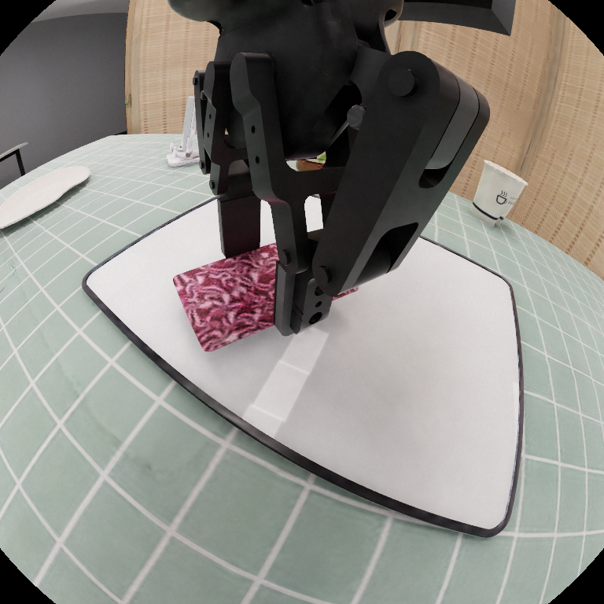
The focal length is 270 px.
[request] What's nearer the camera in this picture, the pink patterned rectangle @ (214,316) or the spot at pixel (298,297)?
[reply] The spot at pixel (298,297)
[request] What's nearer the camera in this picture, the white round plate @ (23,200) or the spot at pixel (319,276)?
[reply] The spot at pixel (319,276)
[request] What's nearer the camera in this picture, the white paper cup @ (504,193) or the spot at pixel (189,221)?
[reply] The spot at pixel (189,221)
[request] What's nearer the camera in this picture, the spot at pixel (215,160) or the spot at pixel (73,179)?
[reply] The spot at pixel (215,160)
